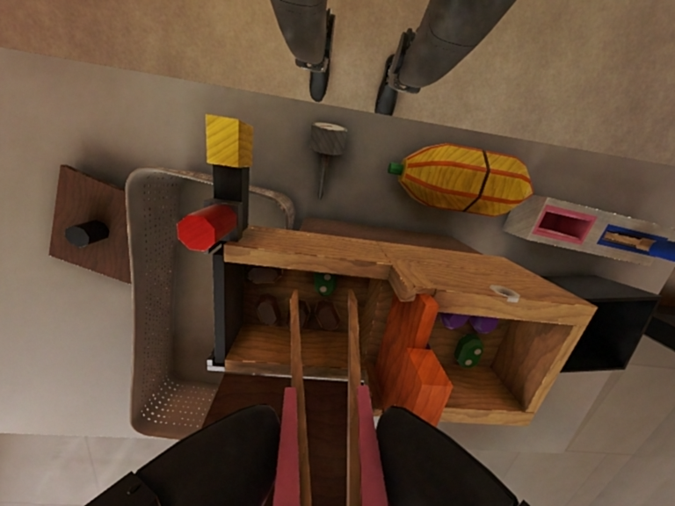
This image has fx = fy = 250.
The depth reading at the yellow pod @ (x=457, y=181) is 6.8 in.
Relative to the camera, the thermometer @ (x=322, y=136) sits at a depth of 6.9 in.
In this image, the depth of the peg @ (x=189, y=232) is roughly 3.7 in.
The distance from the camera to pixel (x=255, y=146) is 7.9 in.
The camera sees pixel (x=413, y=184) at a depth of 7.3 in.
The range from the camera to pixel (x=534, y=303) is 4.4 in.
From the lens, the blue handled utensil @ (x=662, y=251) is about 7.5 in away.
